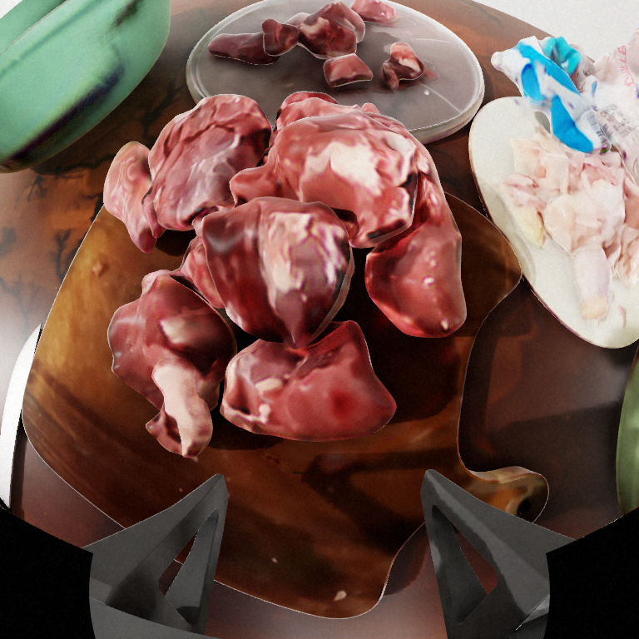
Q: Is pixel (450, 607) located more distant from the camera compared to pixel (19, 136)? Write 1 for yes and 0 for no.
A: 0
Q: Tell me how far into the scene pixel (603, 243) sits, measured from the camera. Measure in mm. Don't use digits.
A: one hundred fifty-four millimetres
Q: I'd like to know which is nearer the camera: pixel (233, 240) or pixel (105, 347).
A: pixel (233, 240)
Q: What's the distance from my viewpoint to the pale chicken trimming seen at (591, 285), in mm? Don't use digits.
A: one hundred sixty-two millimetres
